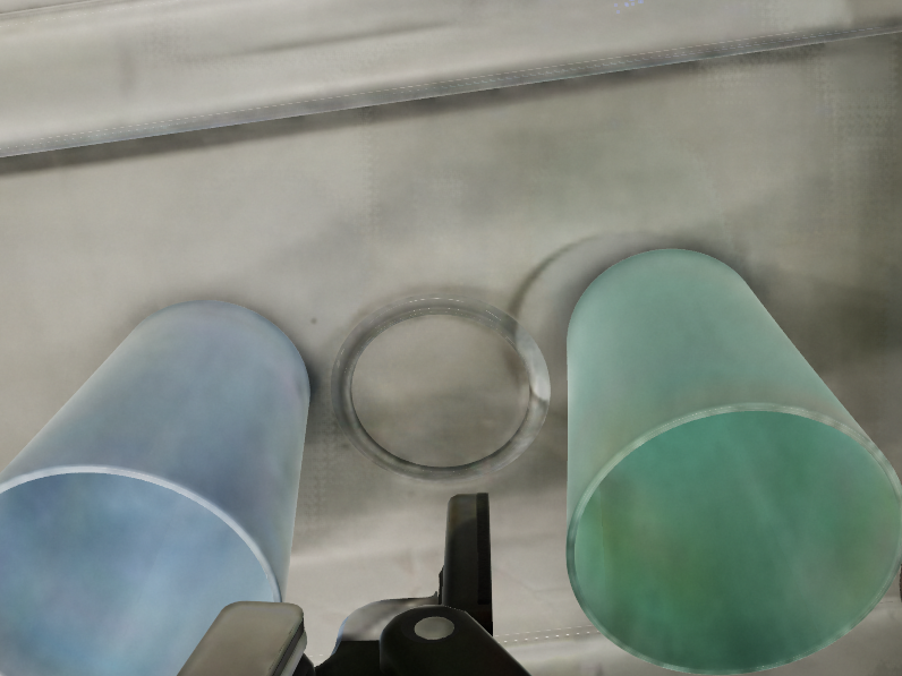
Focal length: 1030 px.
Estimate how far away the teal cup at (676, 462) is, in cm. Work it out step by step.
Actual size ≈ 6.9 cm
Endpoints: (568, 327), (824, 647)
Size in the image = √((824 - 568)² + (647 - 327)²) = 410 px
Depth = focal length × actual size / size in the image = 1030 × 6.9 / 410 = 17.3 cm
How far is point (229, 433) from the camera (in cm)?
16.0
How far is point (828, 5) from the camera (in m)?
0.109
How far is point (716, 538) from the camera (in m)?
0.179
